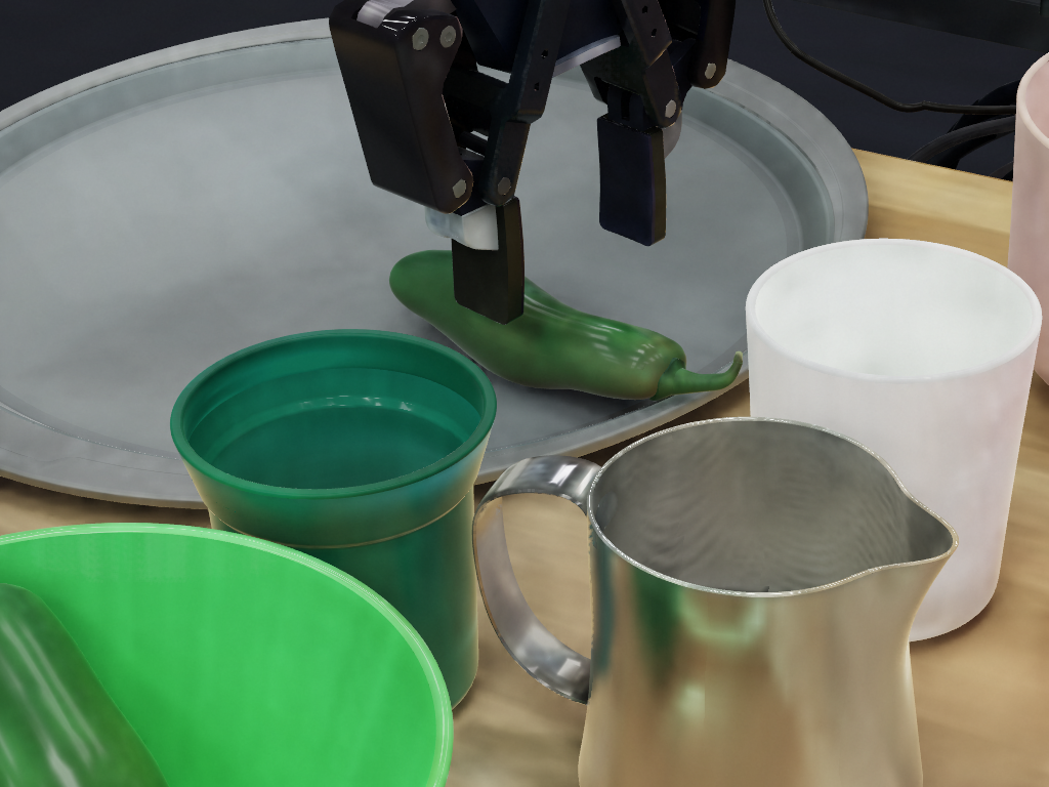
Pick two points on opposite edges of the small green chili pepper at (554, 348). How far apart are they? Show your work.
Real size ≈ 2.6 cm
Opposite edges: (541, 388), (570, 306)
Size in pixels = √((570 - 541)² + (388 - 306)²) = 87 px
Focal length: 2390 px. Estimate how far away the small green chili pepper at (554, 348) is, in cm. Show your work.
Distance from the camera = focal length · real size / size in pixels = 2390 · 2.6 / 87 = 71.4 cm
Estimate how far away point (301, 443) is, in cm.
60.0
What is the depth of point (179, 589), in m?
0.539
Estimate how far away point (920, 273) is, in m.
0.621
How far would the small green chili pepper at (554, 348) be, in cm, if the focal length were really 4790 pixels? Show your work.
Distance from the camera = focal length · real size / size in pixels = 4790 · 2.6 / 87 = 143.1 cm
